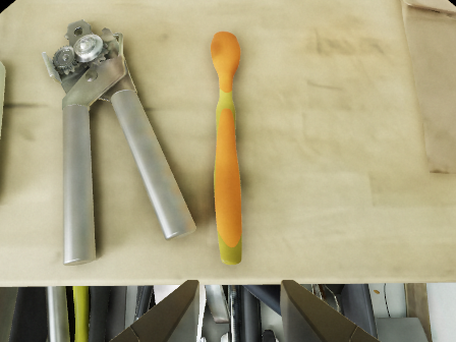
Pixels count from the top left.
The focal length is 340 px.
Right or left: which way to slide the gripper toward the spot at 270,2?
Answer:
right
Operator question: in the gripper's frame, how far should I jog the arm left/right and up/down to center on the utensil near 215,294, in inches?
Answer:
left: 0.8 in; down: 5.0 in
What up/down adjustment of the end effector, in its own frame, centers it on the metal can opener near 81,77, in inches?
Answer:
up: 3.1 in
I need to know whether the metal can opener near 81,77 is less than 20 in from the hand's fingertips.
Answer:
yes
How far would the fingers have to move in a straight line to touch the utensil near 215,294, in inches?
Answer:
9.7 in
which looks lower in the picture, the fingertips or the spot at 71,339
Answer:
the spot at 71,339
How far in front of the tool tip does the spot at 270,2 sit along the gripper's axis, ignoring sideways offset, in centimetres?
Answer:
18.2 cm
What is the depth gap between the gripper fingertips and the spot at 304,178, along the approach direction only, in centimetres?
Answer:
11.0 cm
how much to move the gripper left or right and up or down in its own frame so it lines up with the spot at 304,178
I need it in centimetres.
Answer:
right: 4.4 cm; up: 1.5 cm
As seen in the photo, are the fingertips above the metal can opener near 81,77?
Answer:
no
